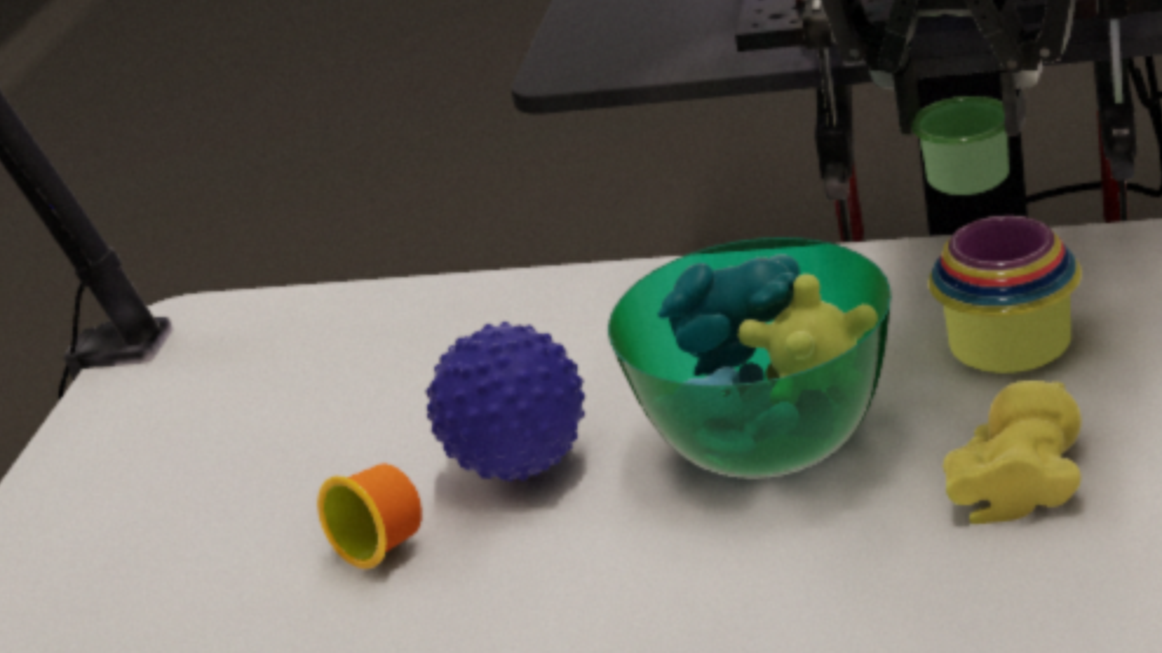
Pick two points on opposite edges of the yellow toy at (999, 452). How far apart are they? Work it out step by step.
Actual span ≈ 5.8 cm
Edge pixels: (951, 452), (1063, 452)
Apparent span = 1063 - 951 = 112 px
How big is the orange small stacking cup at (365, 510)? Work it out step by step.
Actual span ≈ 5.5 cm
Edge pixels: (329, 541), (407, 476)
Apparent span = sqrt((407 - 329)^2 + (541 - 476)^2) = 102 px
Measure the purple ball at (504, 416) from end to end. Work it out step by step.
Actual span ≈ 8.5 cm
Edge pixels: (504, 322), (504, 481)
Apparent span = 481 - 322 = 159 px
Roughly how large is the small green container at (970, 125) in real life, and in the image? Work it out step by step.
Actual span ≈ 4.5 cm
Edge pixels: (923, 149), (1006, 141)
Apparent span = sqrt((1006 - 923)^2 + (149 - 141)^2) = 83 px
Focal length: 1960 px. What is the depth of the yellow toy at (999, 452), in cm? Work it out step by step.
Depth = focal length * actual span / apparent span = 1960 * 5.8 / 112 = 101.5 cm
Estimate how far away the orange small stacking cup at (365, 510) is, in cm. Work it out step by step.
Depth = focal length * actual span / apparent span = 1960 * 5.5 / 102 = 105.7 cm
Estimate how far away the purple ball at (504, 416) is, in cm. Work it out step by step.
Depth = focal length * actual span / apparent span = 1960 * 8.5 / 159 = 104.8 cm
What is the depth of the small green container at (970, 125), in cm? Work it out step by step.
Depth = focal length * actual span / apparent span = 1960 * 4.5 / 83 = 106.3 cm
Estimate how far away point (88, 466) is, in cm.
115.0
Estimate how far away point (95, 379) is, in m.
1.242
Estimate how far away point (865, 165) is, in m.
2.757
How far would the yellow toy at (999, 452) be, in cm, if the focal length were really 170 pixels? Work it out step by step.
Depth = focal length * actual span / apparent span = 170 * 5.8 / 112 = 8.8 cm
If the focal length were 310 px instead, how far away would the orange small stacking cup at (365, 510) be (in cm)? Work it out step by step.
Depth = focal length * actual span / apparent span = 310 * 5.5 / 102 = 16.7 cm
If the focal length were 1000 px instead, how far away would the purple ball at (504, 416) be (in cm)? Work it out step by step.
Depth = focal length * actual span / apparent span = 1000 * 8.5 / 159 = 53.5 cm
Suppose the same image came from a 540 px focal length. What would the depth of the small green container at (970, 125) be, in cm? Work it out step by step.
Depth = focal length * actual span / apparent span = 540 * 4.5 / 83 = 29.3 cm
